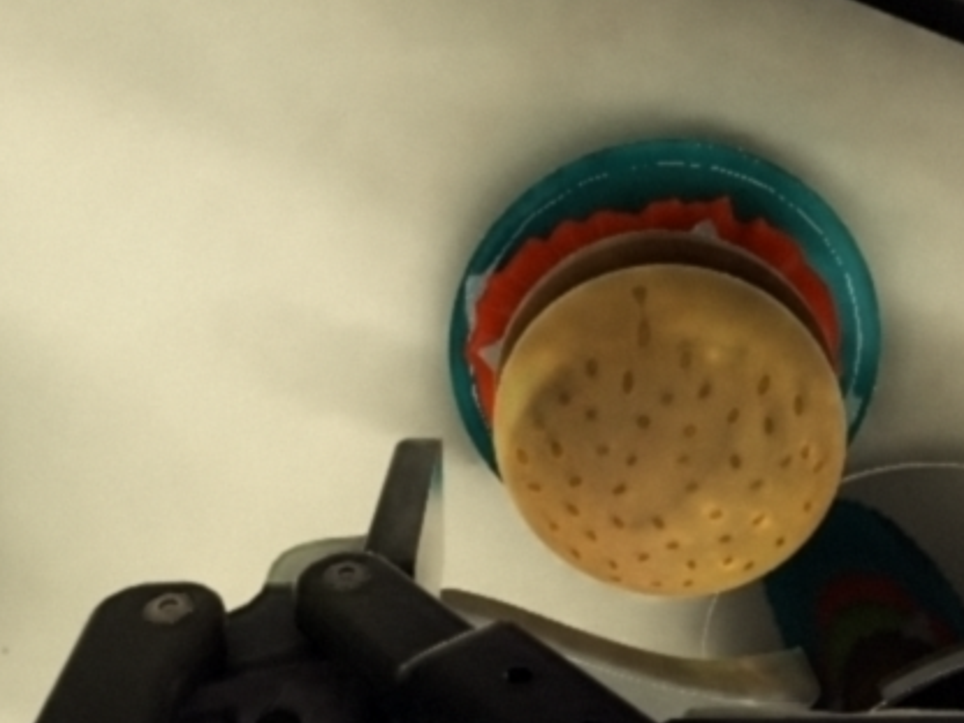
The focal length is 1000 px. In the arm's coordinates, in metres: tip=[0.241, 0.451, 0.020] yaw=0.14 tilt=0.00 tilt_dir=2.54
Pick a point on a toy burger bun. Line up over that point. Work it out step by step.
Toy burger bun: pixel (677, 392)
Going straight down, the gripper lands at: (696, 447)
Offset right in the picture ~ -0.003 m
Offset up in the picture ~ 0.009 m
Picture right, in the arm's axes = (cos(yaw), sin(yaw)) = (cos(0.14), sin(0.14)) = (0.990, 0.140)
Picture up, in the arm's axes = (-sin(yaw), cos(yaw)) = (-0.140, 0.990)
Move = offset right * picture right + offset up * picture up = -0.003 * (0.990, 0.140) + 0.009 * (-0.140, 0.990) = (-0.004, 0.008) m
New position = tip + move = (0.241, 0.451) + (-0.004, 0.008) = (0.237, 0.459) m
Distance to move = sqrt((-0.004)**2 + 0.008**2) = 0.009 m
Already lined up (within 0.02 m)? 0.009 < 0.02, so yes
